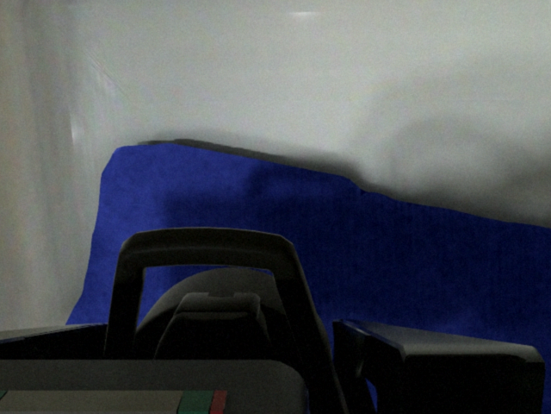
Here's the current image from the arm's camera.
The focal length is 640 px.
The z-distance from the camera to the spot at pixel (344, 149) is eight inches.
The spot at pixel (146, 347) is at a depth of five inches.
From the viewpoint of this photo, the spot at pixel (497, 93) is eight inches away.
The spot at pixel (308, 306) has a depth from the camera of five inches.
